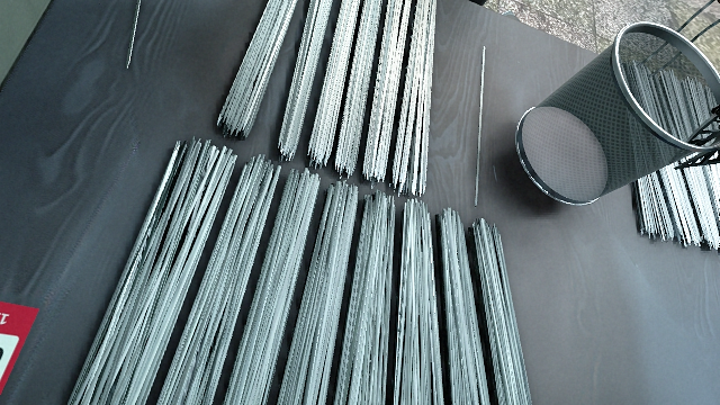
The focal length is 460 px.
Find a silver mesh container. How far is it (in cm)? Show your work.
Pixel: (585, 154)
Endpoints: (604, 49), (656, 170)
Size in pixels = sqrt((656 - 604)^2 + (170 - 49)^2) = 132 px
Real size: about 14.2 cm
Distance = focal length * real size / size in pixels = 460 * 14.2 / 132 = 49.5 cm
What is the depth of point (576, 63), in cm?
76.8
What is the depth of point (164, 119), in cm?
50.2
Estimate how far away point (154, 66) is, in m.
0.52
